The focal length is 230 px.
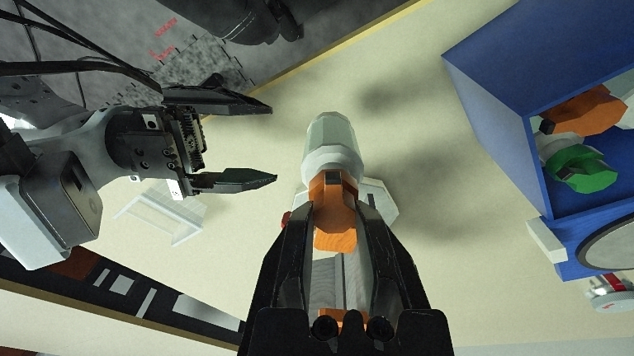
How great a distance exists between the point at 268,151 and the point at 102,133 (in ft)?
0.505

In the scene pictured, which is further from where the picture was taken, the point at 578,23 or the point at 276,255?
the point at 578,23

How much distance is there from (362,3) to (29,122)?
37.00 inches

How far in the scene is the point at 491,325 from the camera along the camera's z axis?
71.0 cm

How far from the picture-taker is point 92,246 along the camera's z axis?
469 mm

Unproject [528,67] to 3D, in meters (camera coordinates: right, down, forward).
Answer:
(0.126, -0.065, 0.135)

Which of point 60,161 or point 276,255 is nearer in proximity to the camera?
point 276,255

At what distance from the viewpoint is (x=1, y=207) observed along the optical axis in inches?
3.78

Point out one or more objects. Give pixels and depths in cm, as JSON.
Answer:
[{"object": "round grey lid", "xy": [617, 301], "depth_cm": 28.6}, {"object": "clear plastic container", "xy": [161, 203], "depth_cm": 30.2}, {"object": "pump bottle", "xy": [335, 194], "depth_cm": 10.3}]

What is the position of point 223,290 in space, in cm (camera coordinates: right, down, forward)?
(-24.8, 29.8, 60.1)

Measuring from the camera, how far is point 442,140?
267 millimetres

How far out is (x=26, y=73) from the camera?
11.0 centimetres

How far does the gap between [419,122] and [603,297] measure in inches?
13.44

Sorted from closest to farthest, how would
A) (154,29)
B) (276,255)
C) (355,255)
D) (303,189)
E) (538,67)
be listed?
(276,255), (538,67), (355,255), (303,189), (154,29)

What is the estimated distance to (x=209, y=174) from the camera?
21.9 centimetres

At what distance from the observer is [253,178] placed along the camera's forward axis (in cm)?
20.2

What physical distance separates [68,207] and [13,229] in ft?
0.063

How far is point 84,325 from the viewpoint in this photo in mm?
892
